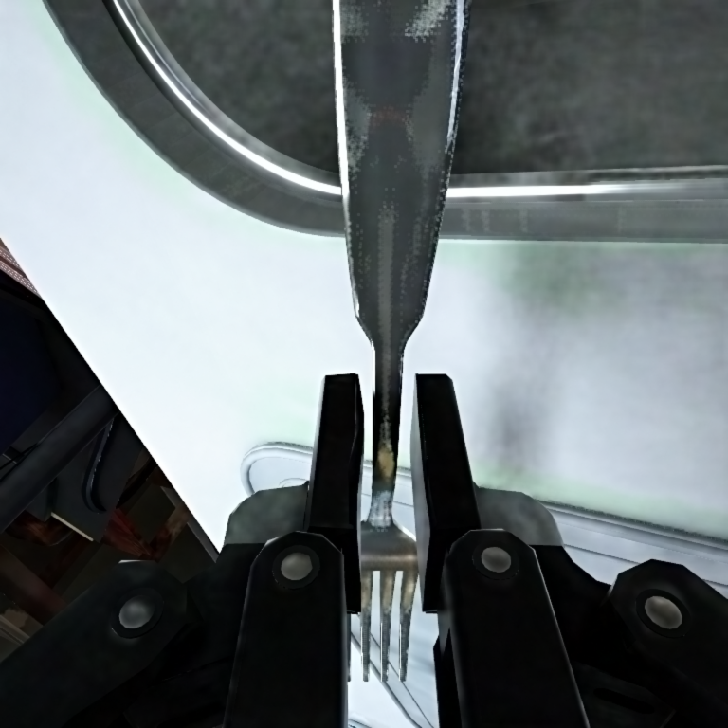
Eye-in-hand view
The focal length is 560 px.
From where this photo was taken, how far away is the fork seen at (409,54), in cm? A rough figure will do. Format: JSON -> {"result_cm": 7}
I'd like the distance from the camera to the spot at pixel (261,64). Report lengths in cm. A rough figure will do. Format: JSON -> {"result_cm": 20}
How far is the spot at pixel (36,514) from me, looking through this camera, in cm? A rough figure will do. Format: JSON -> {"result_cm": 121}
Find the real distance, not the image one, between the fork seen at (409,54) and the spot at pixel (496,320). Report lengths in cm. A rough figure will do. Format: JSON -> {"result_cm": 9}
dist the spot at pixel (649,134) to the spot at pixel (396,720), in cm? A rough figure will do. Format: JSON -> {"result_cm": 51}
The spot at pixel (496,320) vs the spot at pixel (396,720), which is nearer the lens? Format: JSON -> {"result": "spot at pixel (496,320)"}
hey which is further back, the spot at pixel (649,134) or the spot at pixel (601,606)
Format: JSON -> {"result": "spot at pixel (649,134)"}
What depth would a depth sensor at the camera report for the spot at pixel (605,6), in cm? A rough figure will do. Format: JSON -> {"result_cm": 24}
